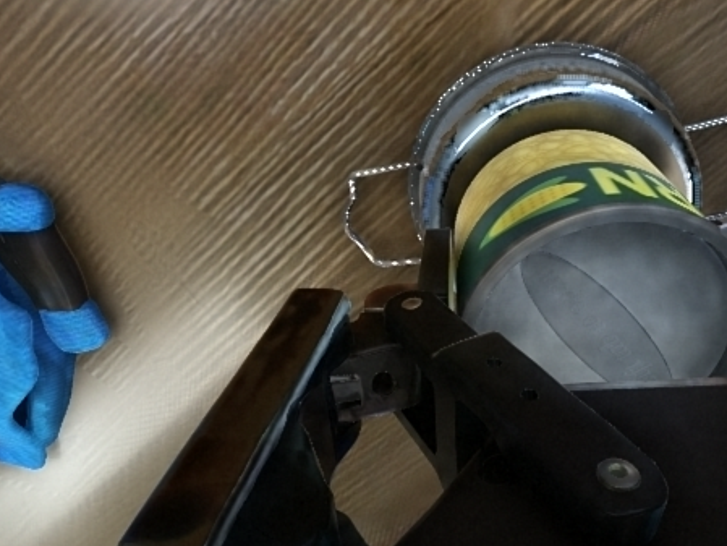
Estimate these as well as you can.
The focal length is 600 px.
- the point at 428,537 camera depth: 75 millimeters.
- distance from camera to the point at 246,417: 89 millimeters.
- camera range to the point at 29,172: 223 millimeters.
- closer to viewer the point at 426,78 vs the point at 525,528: The point at 525,528.
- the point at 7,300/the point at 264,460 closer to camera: The point at 264,460.
